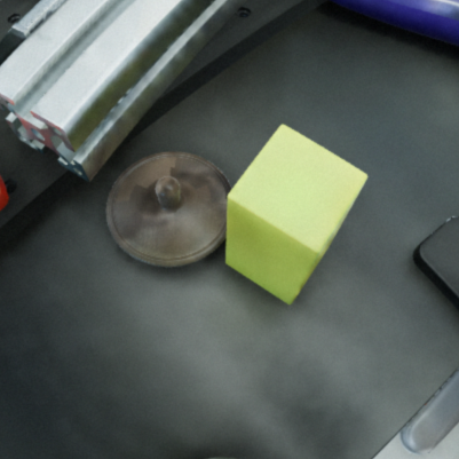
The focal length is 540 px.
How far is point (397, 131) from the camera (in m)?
0.22
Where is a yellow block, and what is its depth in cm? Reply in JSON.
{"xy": [267, 212], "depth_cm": 14.5}
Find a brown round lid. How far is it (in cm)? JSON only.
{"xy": [183, 222], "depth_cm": 19.8}
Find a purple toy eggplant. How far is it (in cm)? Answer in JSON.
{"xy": [449, 1], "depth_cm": 20.7}
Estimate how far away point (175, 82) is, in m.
0.21
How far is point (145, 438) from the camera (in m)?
0.19
